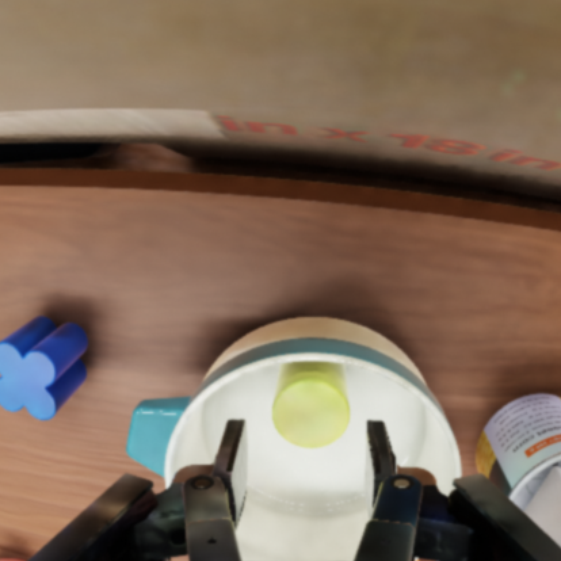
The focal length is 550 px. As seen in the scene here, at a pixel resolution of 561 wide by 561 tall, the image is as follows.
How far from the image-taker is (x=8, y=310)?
268 millimetres

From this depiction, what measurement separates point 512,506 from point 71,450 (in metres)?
0.25

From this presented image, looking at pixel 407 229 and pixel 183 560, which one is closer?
pixel 407 229

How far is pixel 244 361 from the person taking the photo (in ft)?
0.68

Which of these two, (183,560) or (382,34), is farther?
(183,560)

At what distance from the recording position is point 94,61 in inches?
5.79

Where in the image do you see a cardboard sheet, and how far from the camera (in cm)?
(427,38), 11.1 cm

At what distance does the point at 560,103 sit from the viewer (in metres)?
0.14

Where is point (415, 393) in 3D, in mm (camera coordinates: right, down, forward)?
(50, 42, 198)

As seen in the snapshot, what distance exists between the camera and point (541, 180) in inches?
11.01

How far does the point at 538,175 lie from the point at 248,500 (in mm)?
232

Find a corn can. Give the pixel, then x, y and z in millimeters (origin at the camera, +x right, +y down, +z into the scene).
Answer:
(529,431), at (116, 70, 230)

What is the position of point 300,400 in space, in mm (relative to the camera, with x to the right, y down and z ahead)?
(7, 45, 201)

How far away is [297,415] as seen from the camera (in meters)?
0.20

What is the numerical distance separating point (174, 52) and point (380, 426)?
133 millimetres

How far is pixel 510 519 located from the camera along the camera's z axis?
118 millimetres

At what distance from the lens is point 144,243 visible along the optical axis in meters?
0.25

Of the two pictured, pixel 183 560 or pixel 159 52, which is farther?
pixel 183 560

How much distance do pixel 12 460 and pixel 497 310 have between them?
0.29 m
